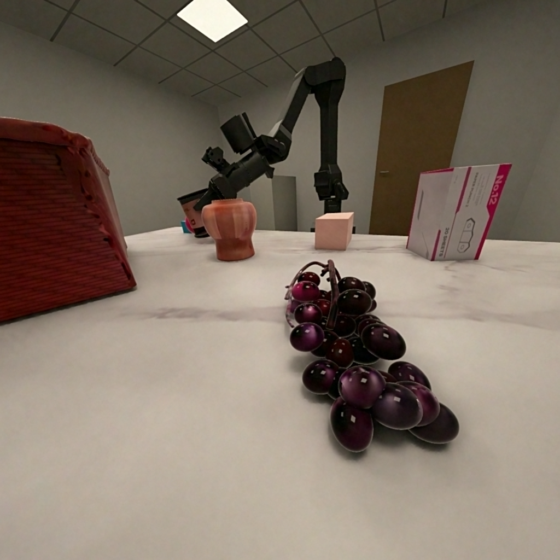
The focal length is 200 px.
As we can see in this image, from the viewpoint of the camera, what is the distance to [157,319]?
0.20 meters

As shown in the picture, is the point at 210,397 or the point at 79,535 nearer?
the point at 79,535

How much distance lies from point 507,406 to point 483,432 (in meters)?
0.03

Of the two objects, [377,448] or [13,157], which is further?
[13,157]

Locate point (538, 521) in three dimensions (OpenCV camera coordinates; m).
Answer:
(0.088, 0.082, 0.068)

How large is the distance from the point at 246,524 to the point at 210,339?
0.368 feet

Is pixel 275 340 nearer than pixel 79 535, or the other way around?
pixel 79 535

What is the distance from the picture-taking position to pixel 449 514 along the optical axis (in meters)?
0.07

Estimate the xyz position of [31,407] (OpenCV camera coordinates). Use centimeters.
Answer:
(-14.8, 7.6, 12.0)

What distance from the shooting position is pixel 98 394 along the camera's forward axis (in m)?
0.13

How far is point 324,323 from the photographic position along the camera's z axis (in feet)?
0.49

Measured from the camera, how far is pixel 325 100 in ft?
1.79

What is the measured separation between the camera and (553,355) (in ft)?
0.43

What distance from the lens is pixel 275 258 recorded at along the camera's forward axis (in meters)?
0.36

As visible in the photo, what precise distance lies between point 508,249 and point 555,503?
400mm

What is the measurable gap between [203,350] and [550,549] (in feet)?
0.57

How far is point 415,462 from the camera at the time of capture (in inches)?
3.33
